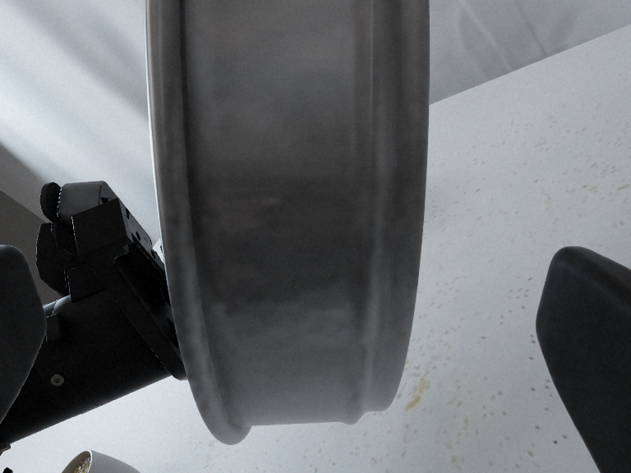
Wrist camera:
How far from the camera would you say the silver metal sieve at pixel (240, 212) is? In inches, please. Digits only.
3.6
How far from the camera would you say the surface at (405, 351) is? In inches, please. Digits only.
4.5
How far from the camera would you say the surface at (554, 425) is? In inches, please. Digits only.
11.2
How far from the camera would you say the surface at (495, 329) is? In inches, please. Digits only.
14.0
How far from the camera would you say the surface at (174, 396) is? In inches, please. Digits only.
24.2
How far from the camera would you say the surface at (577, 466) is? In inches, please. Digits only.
10.4
